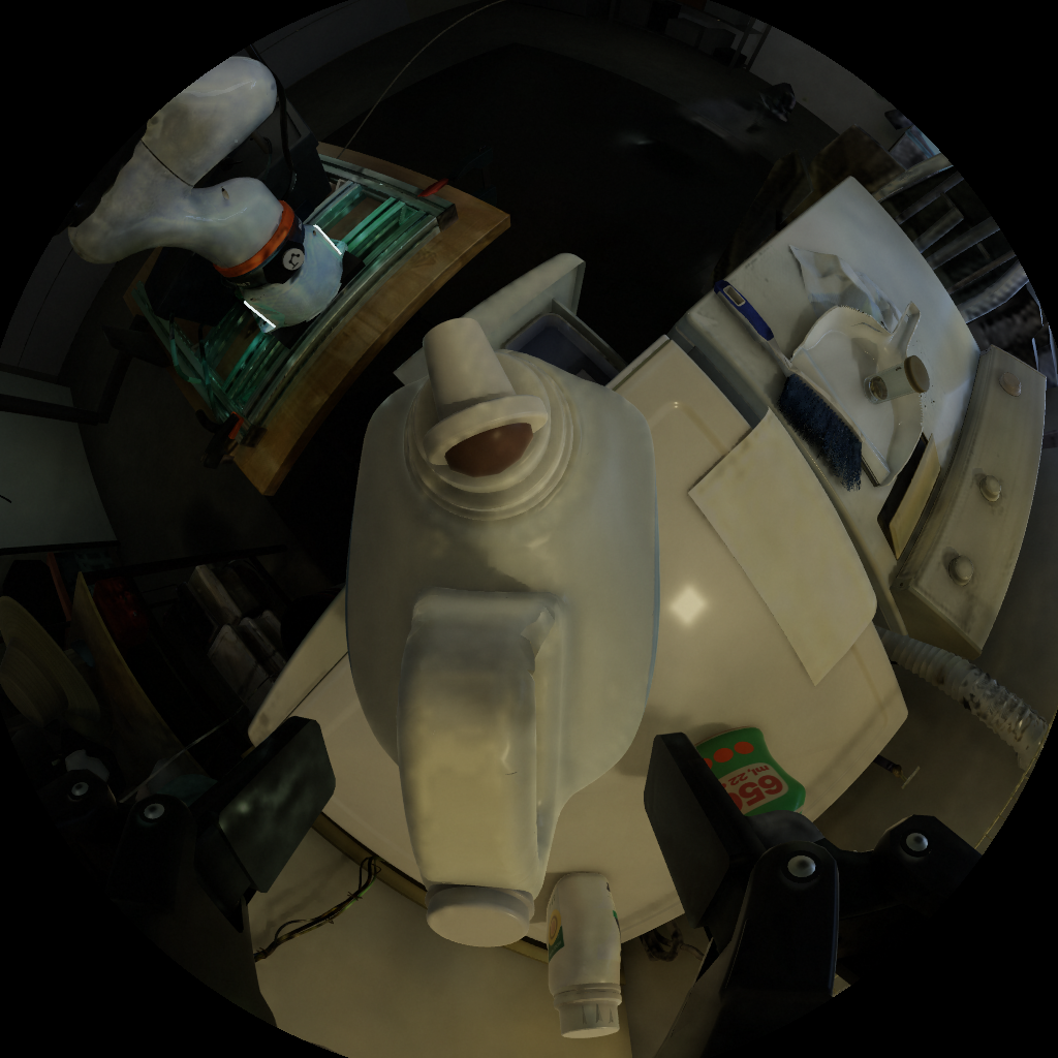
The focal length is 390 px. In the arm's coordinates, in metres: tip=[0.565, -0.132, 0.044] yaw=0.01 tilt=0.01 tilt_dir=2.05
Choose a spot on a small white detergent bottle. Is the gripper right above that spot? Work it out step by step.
Small white detergent bottle: pixel (583, 930)
Going straight down, the gripper lands at: (490, 716)
Error right in the image ≈ 0.070 m
Error up in the image ≈ -0.402 m
Image right, in the arm's axes = (cos(yaw), sin(yaw)) = (cos(0.01), sin(0.01)) = (1.000, 0.010)
Image up, in the arm's axes = (-sin(yaw), cos(yaw)) = (-0.010, 1.000)
Move = error right * image right + error up * image up = 0.070 * (1.000, 0.010) + (-0.402) * (-0.010, 1.000) = (0.074, -0.401) m
Goal = tip + move = (0.565, -0.132) + (0.074, -0.401) = (0.639, -0.533) m
Distance to move = sqrt(0.074^2 + (-0.401)^2) = 0.408 m
Lined up (within 0.02 m)? 0.408 >= 0.02, so no
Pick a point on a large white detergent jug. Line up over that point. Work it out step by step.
Large white detergent jug: pixel (447, 574)
Going straight down, the gripper lands at: (490, 716)
Error right in the image ≈ -0.019 m
Error up in the image ≈ 0.032 m
Image right, in the arm's axes = (cos(yaw), sin(yaw)) = (cos(0.01), sin(0.01)) = (1.000, 0.010)
Image up, in the arm's axes = (-sin(yaw), cos(yaw)) = (-0.010, 1.000)
Move = error right * image right + error up * image up = -0.019 * (1.000, 0.010) + 0.032 * (-0.010, 1.000) = (-0.019, 0.032) m
Goal = tip + move = (0.565, -0.132) + (-0.019, 0.032) = (0.546, -0.100) m
Distance to move = sqrt((-0.019)^2 + 0.032^2) = 0.037 m
Lined up to begin with (within 0.02 m)? 0.037 >= 0.02, so no
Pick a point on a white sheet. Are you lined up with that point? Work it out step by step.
White sheet: pixel (756, 487)
Going straight down, the gripper lands at: (490, 716)
Error right in the image ≈ 0.228 m
Error up in the image ≈ 0.080 m
Image right, in the arm's axes = (cos(yaw), sin(yaw)) = (cos(0.01), sin(0.01)) = (1.000, 0.010)
Image up, in the arm's axes = (-sin(yaw), cos(yaw)) = (-0.010, 1.000)
Move = error right * image right + error up * image up = 0.228 * (1.000, 0.010) + 0.080 * (-0.010, 1.000) = (0.227, 0.082) m
Goal = tip + move = (0.565, -0.132) + (0.227, 0.082) = (0.792, -0.050) m
Distance to move = sqrt(0.227^2 + 0.082^2) = 0.241 m
Lined up (within 0.02 m)? 0.241 >= 0.02, so no
